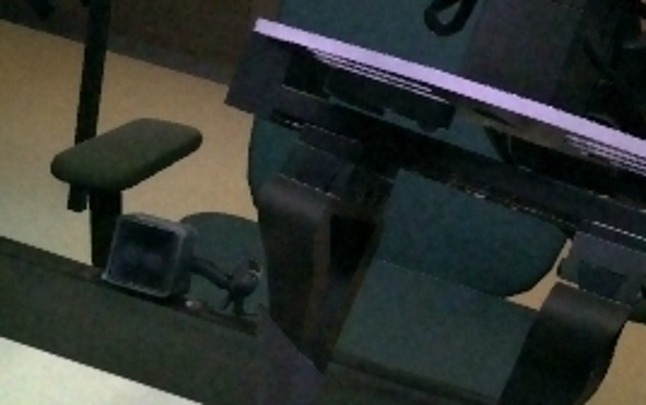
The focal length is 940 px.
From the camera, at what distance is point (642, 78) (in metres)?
0.31

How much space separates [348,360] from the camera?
0.61 meters

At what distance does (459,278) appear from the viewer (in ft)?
3.92

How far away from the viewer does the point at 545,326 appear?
0.724 feet

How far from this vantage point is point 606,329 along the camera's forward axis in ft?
0.71

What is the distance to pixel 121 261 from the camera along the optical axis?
62.9cm

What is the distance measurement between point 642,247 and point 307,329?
3.61 inches

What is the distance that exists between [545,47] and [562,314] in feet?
0.23

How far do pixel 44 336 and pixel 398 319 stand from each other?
53.8 centimetres

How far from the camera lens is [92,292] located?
24.68 inches

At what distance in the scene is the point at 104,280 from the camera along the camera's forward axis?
646 millimetres

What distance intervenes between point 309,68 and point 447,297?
877 mm

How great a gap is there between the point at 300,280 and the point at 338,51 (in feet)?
0.20

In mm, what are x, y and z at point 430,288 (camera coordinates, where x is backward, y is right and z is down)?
(-1142, 132, 105)

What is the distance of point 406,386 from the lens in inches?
23.08

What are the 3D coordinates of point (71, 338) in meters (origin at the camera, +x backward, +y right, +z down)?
(-0.571, -0.150, 0.081)

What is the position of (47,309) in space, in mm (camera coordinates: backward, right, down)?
(-596, -171, 67)
